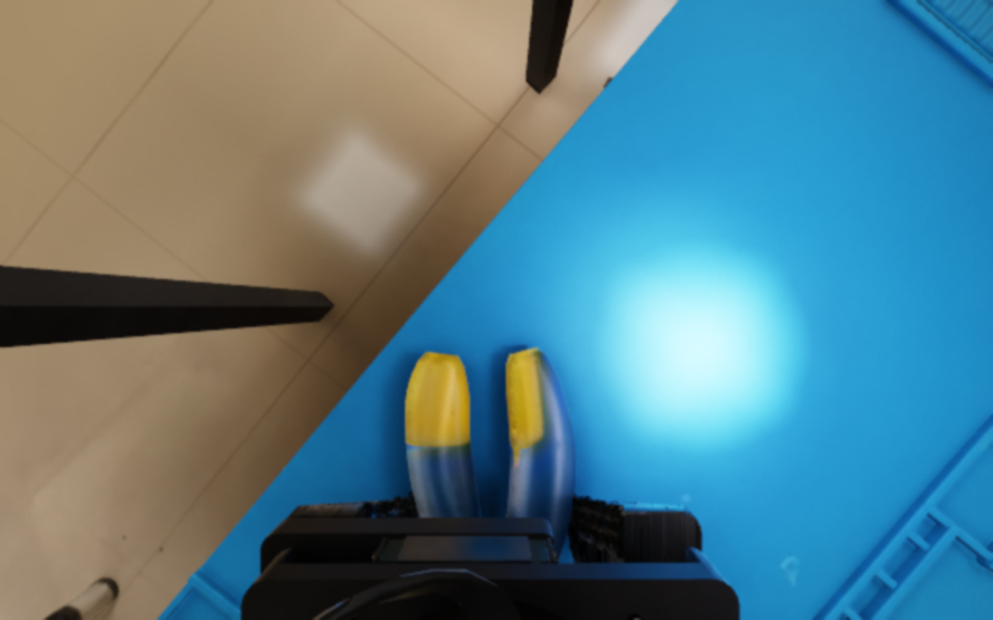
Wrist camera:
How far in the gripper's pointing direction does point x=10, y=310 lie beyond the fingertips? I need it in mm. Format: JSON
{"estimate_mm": 121}

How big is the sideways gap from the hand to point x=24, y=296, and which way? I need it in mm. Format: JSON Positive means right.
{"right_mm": -333}

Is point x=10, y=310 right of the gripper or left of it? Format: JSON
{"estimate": "left"}

